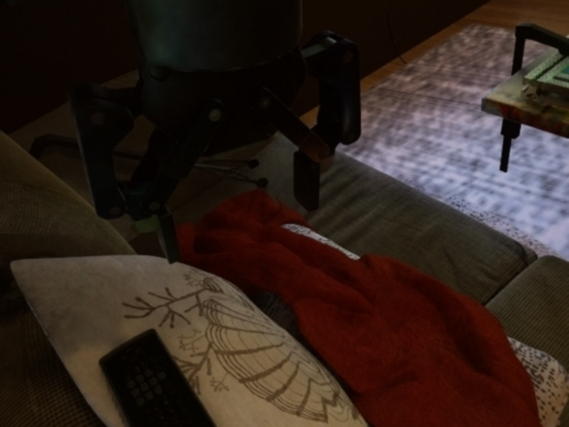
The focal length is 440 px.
Checking: how far is the long thin dark pole at <252, 164> from my camera right now? -> 131.5cm
How far is the black remote at <161, 384> from me, looking through this camera? -> 35.4cm
What's the z-distance of the point at <249, 102> from the camera? -> 21.4cm
Checking: how far is the long thin dark pole at <252, 164> from the black remote at <161, 384>? -> 100.2cm
The point at <223, 168> nearer to the lens than the point at <300, 347>? Yes or no? -> no
